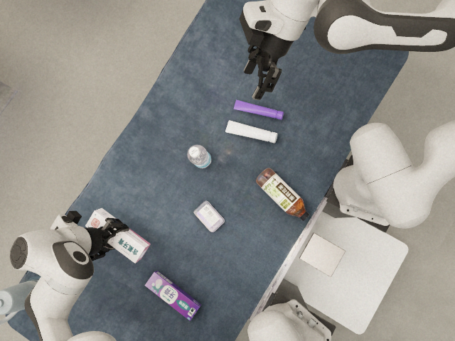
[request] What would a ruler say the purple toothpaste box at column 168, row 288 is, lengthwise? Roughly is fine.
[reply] 7 in
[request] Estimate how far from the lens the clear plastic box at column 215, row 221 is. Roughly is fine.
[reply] 48 in
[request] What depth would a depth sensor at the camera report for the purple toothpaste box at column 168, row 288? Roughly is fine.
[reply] 47 in
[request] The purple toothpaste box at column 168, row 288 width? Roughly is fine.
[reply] 2 in
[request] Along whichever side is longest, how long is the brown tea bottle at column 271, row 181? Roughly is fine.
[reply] 7 in
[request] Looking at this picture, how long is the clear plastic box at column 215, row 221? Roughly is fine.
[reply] 4 in
